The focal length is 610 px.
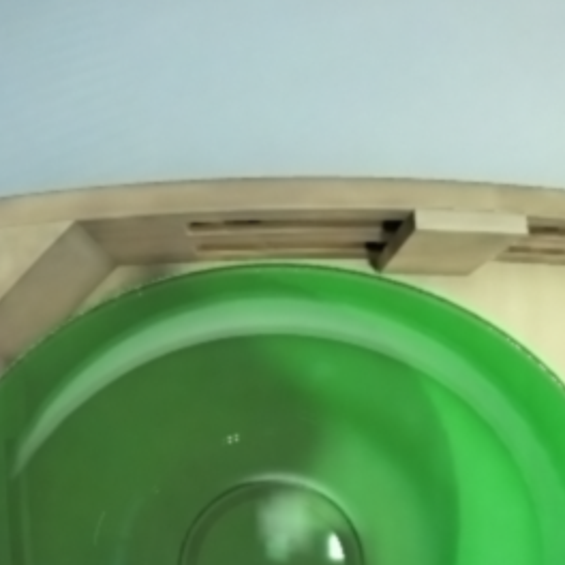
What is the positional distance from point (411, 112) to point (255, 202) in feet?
0.312

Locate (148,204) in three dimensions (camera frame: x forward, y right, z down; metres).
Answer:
(0.147, -0.032, -0.020)

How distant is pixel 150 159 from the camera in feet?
0.678

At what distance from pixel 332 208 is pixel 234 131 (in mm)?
76

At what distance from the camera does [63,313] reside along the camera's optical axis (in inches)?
7.17

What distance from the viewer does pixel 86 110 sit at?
21.1 cm

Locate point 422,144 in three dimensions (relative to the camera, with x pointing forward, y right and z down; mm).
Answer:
(212, 49, -50)

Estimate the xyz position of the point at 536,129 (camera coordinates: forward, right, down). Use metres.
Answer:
(0.216, 0.094, -0.061)

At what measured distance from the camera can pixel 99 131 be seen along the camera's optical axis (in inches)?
8.22

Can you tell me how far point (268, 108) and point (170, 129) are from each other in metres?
0.035

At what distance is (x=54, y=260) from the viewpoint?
0.498 ft

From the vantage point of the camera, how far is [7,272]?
0.142 m

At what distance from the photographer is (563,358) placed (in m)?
0.191

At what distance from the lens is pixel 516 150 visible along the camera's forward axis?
0.213 metres

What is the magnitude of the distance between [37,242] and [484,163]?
15.1 centimetres

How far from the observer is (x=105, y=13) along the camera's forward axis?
221mm

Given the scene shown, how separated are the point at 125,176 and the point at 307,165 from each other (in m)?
0.061
